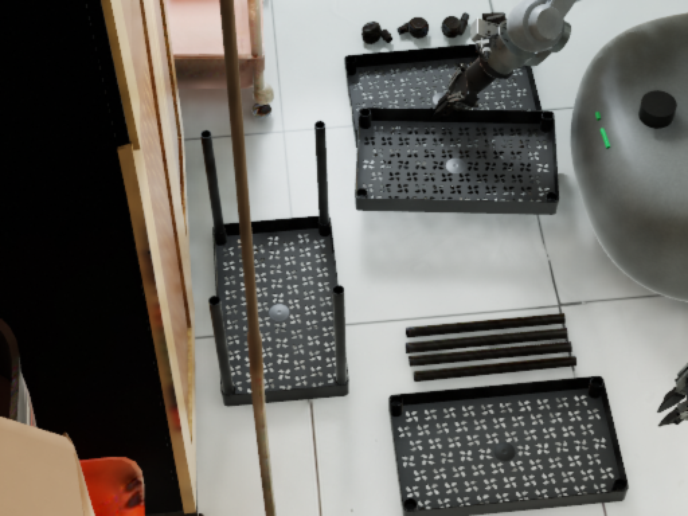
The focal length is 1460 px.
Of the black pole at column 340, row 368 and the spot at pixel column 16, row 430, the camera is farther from the black pole at column 340, row 368.
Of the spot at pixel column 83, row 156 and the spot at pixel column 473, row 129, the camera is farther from the spot at pixel column 473, row 129.
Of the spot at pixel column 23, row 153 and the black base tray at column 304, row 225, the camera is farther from the black base tray at column 304, row 225.
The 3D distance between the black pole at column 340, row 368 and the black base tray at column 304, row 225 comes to 0.37 meters.
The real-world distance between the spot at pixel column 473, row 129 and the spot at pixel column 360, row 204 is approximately 0.28 meters.
